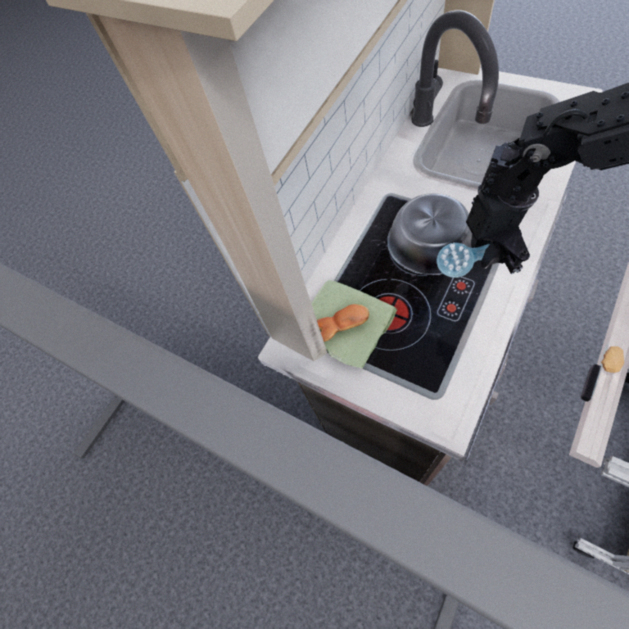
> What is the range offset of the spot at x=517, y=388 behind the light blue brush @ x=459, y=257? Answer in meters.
0.637
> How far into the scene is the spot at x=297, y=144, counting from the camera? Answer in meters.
0.329
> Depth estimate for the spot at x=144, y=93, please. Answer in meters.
0.261
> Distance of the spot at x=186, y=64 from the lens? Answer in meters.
0.208
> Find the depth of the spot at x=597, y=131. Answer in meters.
0.294
